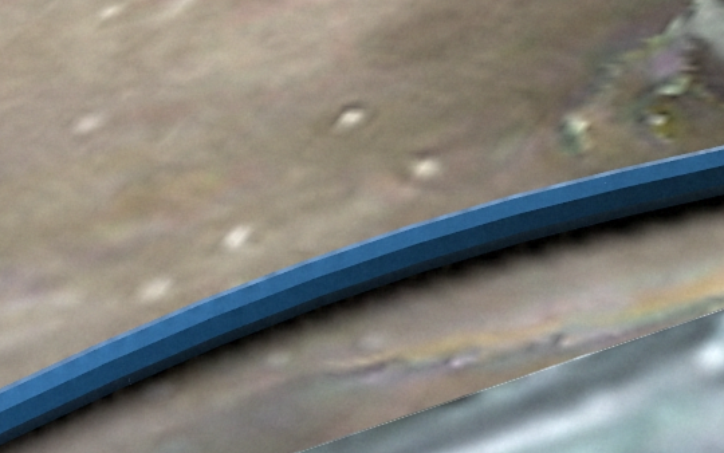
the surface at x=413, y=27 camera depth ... 286 mm
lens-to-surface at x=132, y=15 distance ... 305 mm
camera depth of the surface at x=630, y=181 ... 238 mm
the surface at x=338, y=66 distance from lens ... 282 mm
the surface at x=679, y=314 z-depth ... 226 mm
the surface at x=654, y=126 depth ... 256 mm
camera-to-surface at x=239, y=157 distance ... 269 mm
